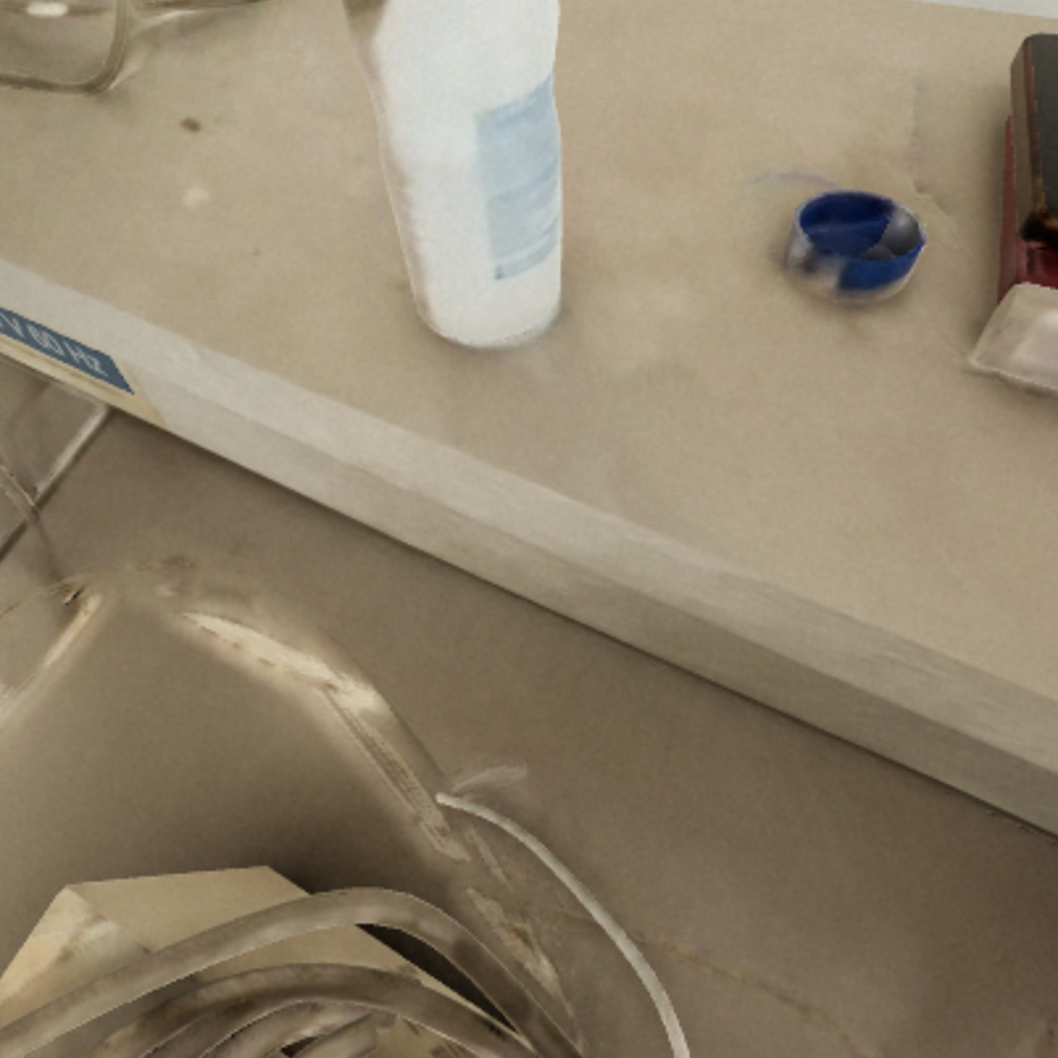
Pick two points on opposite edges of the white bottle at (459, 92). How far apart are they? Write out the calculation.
Real span ≈ 4.4 cm
Opposite edges: (371, 101), (552, 84)
Apparent span = √((552 - 371)² + (101 - 84)²) = 182 px
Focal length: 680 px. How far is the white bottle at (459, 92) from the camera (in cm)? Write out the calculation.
Depth = focal length × real span / apparent span = 680 × 4.4 / 182 = 16.4 cm
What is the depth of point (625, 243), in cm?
23.8
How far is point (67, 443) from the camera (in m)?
0.339
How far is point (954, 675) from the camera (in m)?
0.160
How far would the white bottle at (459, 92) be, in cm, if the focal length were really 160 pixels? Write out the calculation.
Depth = focal length × real span / apparent span = 160 × 4.4 / 182 = 3.9 cm
